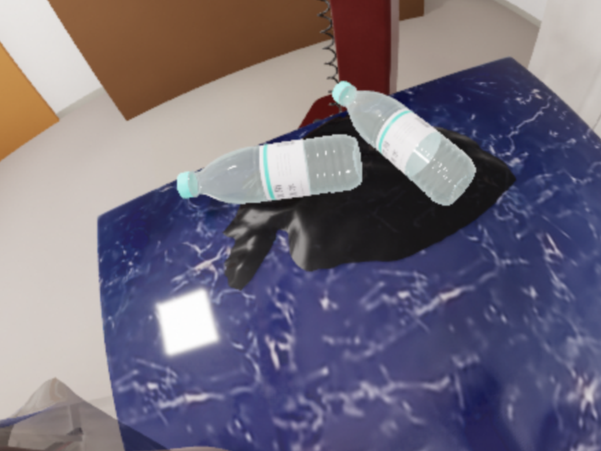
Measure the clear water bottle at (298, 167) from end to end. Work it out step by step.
True span: about 19.5 cm
Opposite edges: (188, 184), (360, 159)
Span in pixels = sqrt((360 - 188)^2 + (184 - 159)^2) = 174 px
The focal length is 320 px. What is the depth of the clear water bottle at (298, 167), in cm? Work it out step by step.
Depth = focal length * true span / span in pixels = 320 * 19.5 / 174 = 35.9 cm
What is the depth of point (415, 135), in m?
0.304
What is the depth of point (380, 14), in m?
0.554
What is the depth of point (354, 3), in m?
0.563
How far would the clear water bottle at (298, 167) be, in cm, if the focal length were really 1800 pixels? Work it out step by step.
Depth = focal length * true span / span in pixels = 1800 * 19.5 / 174 = 201.7 cm
